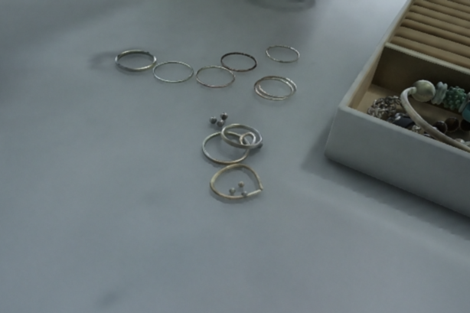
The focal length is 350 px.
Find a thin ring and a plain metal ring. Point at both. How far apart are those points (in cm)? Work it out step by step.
Thin ring: at (211, 184), depth ≈ 12.7 cm
Plain metal ring: at (146, 53), depth ≈ 18.6 cm
Offset across the image ≈ 8.0 cm
Depth offset = 18.6 − 12.7 = 5.9 cm
Distance = √(offset across the image² + depth offset²) = √(8.0² + 5.9²) = 9.9 cm
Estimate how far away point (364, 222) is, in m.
0.126
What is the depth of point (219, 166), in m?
0.137
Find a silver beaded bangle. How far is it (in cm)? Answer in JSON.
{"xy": [420, 91], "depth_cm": 16.1}
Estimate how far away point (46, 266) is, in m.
0.100
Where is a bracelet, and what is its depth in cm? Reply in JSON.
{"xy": [445, 126], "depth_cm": 15.7}
